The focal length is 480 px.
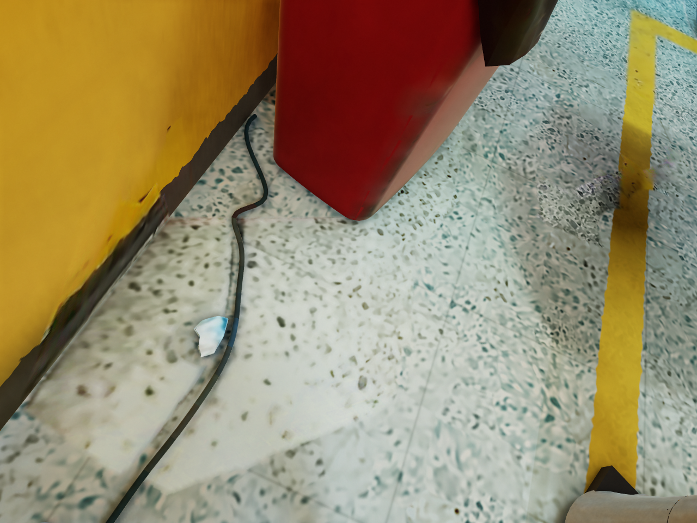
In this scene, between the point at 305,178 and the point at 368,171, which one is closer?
the point at 368,171

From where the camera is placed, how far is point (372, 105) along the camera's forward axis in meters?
0.570

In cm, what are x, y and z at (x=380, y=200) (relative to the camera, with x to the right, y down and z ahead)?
(4.8, -9.3, 72.3)

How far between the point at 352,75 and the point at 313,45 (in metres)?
0.059

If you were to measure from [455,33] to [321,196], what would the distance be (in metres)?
0.354

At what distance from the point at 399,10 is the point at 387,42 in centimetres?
3.7

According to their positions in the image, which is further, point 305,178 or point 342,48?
point 305,178

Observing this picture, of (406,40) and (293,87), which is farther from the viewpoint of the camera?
(293,87)

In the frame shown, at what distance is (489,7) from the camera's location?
1.344 ft

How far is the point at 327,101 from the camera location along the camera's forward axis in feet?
1.996

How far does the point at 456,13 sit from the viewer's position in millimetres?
439

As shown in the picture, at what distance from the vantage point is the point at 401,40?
1.600 feet

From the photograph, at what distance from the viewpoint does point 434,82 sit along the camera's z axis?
0.508 meters

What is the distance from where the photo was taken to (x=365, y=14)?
0.492m

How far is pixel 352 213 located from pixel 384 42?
0.954 ft

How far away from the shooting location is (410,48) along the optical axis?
48.9 centimetres

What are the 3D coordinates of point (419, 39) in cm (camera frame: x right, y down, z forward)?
(7.0, -22.1, 47.6)
